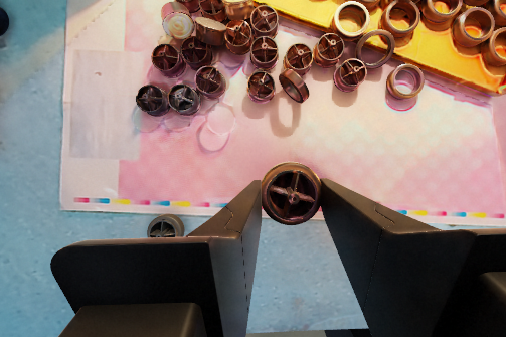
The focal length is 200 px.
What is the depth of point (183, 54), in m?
0.190
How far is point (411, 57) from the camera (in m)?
0.193
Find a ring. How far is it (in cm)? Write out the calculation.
Location: (348, 7)
Endpoints: (337, 34), (364, 7)
Size in pixels = sqrt((364 - 337)**2 + (34 - 7)**2) = 38 px
Real size ~ 3.4 cm
Depth = focal length * real size / size in pixels = 200 * 3.4 / 38 = 17.9 cm
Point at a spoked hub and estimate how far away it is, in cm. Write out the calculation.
Location: (293, 205)
Endpoints: (266, 195), (317, 195)
Size in pixels = 317 - 266 = 51 px
Real size ~ 2.6 cm
Depth = focal length * real size / size in pixels = 200 * 2.6 / 51 = 10.2 cm
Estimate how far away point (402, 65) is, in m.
0.193
